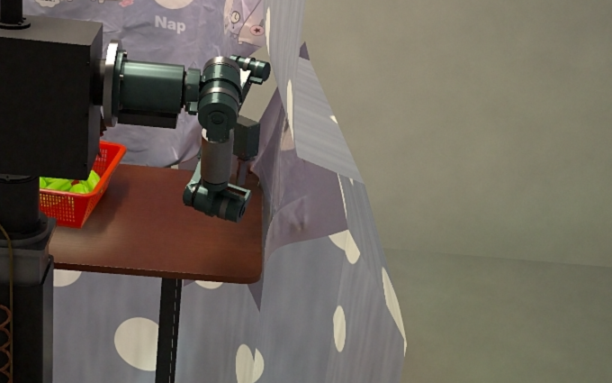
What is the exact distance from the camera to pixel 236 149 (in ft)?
7.636

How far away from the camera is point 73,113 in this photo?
1786 millimetres

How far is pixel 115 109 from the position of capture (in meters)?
1.815

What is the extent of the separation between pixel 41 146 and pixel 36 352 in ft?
1.532

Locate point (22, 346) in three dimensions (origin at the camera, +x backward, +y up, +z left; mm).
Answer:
(-2001, -319, 584)

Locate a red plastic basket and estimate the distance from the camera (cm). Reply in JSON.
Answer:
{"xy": [113, 157], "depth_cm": 256.3}

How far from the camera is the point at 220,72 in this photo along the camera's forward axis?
184.6 centimetres

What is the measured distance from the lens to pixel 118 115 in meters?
1.836

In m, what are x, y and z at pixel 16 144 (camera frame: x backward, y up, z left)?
(-1.806, 0.087, 0.537)

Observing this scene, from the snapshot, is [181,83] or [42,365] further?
[42,365]

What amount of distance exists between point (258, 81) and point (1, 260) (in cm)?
70.6

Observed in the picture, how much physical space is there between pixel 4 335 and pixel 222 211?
51.7 cm

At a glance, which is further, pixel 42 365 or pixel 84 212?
pixel 84 212

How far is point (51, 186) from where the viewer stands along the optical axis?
2.405 metres

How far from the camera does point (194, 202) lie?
2.127m

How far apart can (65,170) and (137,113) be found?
0.172 m

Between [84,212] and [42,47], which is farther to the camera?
[84,212]

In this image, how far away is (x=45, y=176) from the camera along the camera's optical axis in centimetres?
183.5
